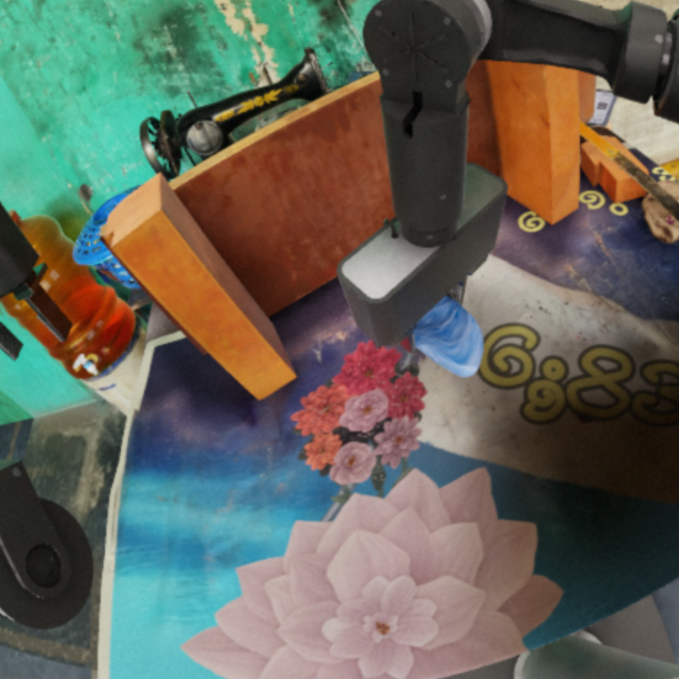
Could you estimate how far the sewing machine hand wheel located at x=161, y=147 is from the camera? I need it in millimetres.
733
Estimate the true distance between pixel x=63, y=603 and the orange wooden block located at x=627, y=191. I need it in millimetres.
694
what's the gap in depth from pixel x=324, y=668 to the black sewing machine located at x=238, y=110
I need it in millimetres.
399
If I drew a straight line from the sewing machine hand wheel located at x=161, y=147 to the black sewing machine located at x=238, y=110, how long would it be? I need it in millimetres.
166
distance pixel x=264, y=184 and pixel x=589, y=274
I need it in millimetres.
382
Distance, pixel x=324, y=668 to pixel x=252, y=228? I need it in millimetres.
446
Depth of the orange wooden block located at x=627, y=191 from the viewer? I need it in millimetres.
477
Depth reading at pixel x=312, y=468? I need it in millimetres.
439
